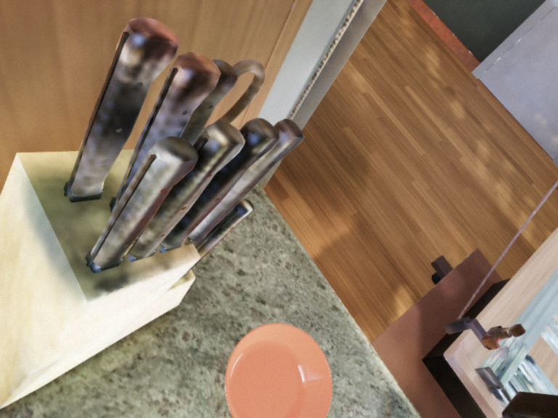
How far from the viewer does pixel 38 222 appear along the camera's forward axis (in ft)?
0.723

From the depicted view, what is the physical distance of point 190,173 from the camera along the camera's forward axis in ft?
0.588

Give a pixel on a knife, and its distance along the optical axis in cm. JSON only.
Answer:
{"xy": [158, 164], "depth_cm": 15.5}

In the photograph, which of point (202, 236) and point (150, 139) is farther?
point (202, 236)

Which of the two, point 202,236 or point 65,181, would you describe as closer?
point 65,181

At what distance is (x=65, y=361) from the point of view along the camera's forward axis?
30.5cm

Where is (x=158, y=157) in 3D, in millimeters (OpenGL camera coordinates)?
(-50, 21, -154)

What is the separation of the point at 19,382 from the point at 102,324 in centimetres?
8.3

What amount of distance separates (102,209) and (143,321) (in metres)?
0.185

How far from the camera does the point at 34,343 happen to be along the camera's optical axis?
0.818 feet

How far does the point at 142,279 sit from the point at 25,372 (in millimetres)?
126

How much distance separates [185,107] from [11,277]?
185mm

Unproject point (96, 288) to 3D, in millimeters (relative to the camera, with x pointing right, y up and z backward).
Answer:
(-103, -45, -208)

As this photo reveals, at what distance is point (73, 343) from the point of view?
0.262 metres

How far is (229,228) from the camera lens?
0.896 ft

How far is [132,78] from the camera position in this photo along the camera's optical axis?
16.9 centimetres

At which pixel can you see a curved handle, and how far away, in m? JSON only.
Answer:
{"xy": [251, 93], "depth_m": 0.279}

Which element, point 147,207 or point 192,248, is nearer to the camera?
point 147,207

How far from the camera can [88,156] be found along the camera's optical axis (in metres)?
0.203
